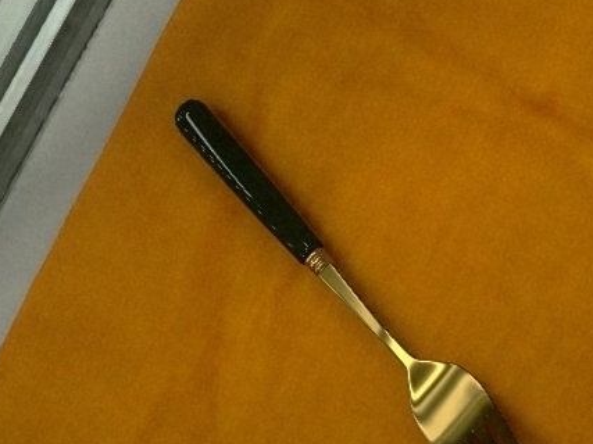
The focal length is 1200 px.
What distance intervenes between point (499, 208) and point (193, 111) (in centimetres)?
12.1

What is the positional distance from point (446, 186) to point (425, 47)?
5.2 cm

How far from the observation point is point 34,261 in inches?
18.57

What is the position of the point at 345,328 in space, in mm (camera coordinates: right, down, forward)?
(16, 35, 400)

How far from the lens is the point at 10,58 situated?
0.51 m

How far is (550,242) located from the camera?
0.38 metres

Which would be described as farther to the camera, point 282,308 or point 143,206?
point 143,206

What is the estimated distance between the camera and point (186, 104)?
0.44 meters

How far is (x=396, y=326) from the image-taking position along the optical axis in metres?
0.39

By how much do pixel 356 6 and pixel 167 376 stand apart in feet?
0.49

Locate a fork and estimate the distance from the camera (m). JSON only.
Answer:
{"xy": [449, 397], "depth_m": 0.375}

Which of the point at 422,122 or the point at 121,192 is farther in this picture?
the point at 121,192

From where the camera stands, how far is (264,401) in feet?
1.33

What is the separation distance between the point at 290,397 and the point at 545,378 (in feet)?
0.28

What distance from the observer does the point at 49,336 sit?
1.489 ft

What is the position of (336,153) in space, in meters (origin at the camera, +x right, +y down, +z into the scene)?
(0.014, -0.024, 0.419)

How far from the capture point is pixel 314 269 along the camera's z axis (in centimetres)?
40.2

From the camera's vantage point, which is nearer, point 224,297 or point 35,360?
point 224,297
